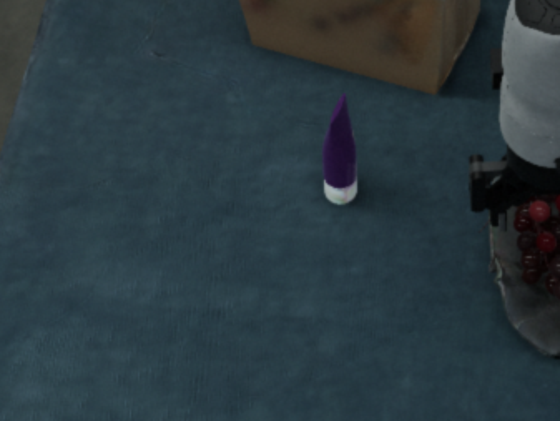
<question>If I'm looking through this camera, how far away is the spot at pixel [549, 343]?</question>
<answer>Around 1.38 m</answer>
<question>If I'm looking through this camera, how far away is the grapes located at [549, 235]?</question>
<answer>Around 1.36 m</answer>
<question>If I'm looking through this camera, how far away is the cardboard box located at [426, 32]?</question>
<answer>Around 1.49 m</answer>
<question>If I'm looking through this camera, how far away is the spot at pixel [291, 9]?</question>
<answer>Around 1.54 m</answer>
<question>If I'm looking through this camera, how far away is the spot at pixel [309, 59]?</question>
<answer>Around 1.60 m</answer>
